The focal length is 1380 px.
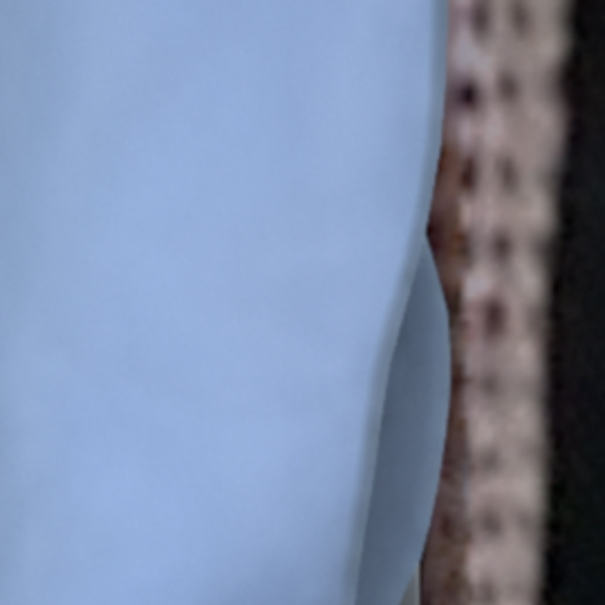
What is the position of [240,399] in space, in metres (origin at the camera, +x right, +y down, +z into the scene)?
(-0.005, 0.008, 0.114)

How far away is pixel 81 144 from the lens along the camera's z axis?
11.2 centimetres

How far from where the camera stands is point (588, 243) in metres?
0.154

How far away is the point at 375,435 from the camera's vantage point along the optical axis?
0.115 meters

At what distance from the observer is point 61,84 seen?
0.363ft

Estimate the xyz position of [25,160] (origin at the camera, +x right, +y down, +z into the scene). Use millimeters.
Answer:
(-22, -11, 112)

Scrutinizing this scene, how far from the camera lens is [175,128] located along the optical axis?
0.111m

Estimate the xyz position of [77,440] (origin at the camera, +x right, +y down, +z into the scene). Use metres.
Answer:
(-0.019, 0.012, 0.117)

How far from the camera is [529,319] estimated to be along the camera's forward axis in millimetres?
156

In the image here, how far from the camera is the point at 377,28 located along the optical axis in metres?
0.109

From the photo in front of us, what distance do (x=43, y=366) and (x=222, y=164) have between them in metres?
0.023

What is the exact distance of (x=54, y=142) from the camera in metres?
0.112

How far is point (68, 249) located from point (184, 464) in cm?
2.0

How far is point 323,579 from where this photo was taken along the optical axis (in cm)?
11.7
